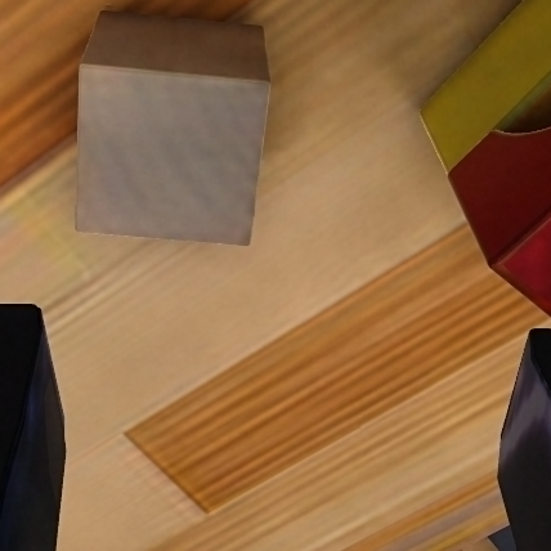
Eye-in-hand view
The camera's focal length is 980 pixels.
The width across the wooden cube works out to 29 mm.
